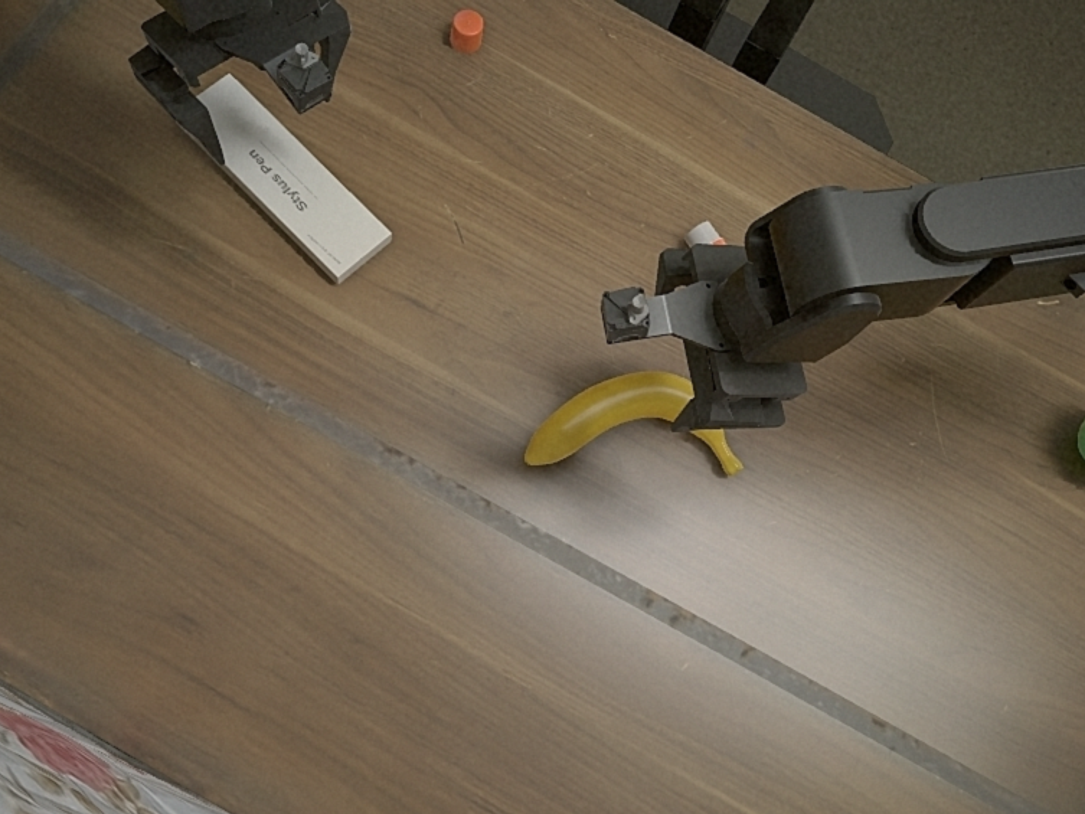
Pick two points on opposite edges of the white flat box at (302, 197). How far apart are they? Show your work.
Physical size ~ 19.6 cm
Edges: (199, 93), (365, 260)
Size in pixels = sqrt((365 - 199)**2 + (260 - 93)**2) = 235 px
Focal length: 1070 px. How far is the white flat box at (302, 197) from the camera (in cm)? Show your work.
Depth = focal length * physical size / size in pixels = 1070 * 19.6 / 235 = 89.2 cm
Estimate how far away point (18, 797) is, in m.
0.46
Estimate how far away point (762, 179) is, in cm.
93.9
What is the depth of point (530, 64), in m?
0.94
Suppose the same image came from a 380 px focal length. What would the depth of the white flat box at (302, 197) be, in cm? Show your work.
Depth = focal length * physical size / size in pixels = 380 * 19.6 / 235 = 31.7 cm
